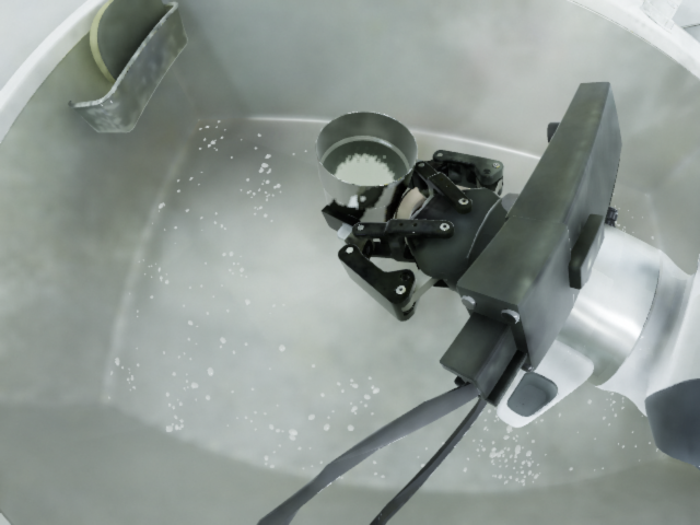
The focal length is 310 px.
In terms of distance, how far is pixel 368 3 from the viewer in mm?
214

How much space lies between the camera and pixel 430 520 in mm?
169

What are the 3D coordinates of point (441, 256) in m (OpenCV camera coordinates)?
(0.055, -0.004, 0.183)

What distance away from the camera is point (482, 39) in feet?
0.735

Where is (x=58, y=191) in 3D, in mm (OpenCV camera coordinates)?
(-257, -62, 187)

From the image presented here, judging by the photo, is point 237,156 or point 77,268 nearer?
point 77,268

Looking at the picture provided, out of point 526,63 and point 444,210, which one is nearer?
point 444,210

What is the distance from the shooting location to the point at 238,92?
33.1 cm

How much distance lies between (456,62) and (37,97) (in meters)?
0.385

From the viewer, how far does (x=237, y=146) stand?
36.2 centimetres

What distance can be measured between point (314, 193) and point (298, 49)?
0.160 meters

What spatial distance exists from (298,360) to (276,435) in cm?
7.5

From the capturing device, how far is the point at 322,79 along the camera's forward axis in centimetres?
30.5

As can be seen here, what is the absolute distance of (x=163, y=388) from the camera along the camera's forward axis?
0.860ft

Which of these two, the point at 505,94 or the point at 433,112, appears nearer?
the point at 505,94

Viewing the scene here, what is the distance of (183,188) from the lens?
340mm

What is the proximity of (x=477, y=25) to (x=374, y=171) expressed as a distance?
0.174 m
